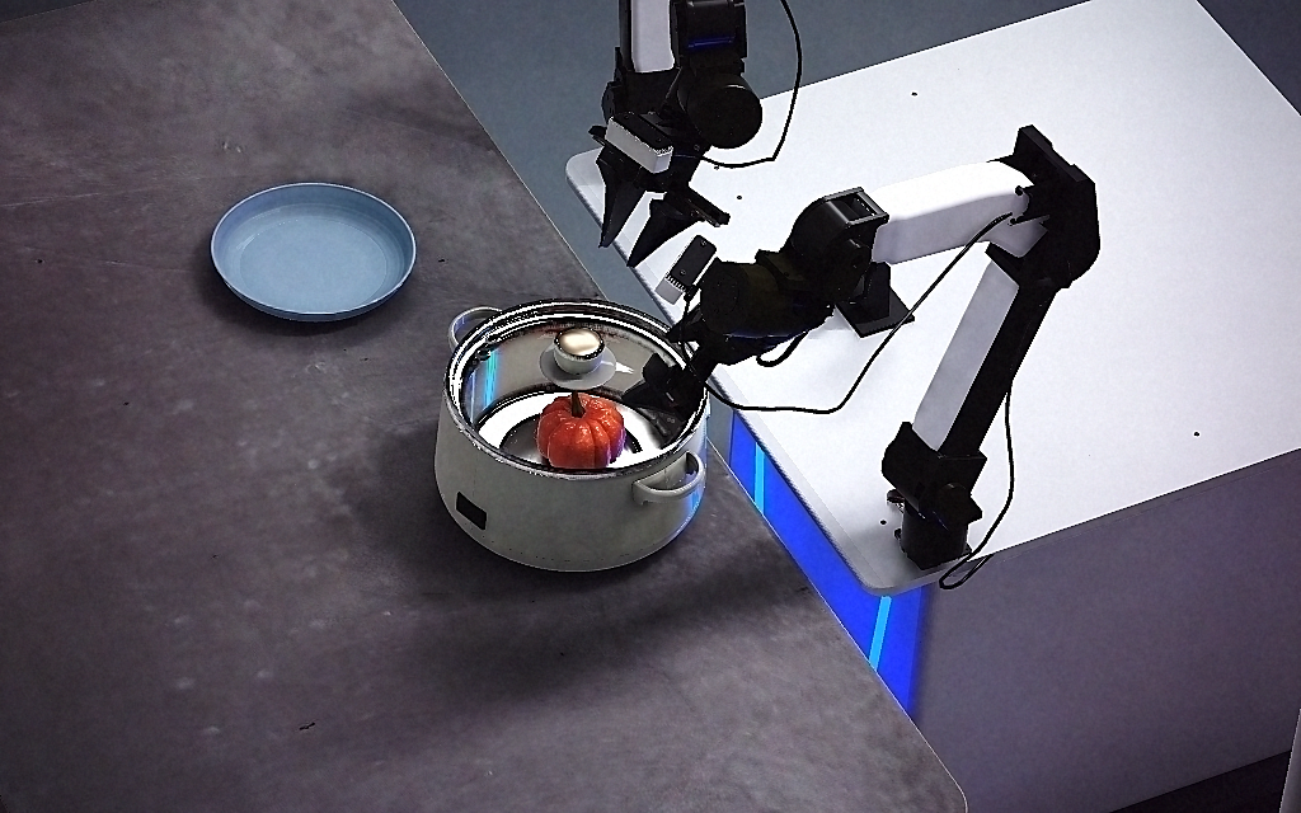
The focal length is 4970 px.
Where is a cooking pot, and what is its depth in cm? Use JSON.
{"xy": [512, 516], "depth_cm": 446.2}
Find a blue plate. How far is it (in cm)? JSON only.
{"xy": [330, 271], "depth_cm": 481.1}
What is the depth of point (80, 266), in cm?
480.2
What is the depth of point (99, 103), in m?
4.99
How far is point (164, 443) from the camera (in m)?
4.62
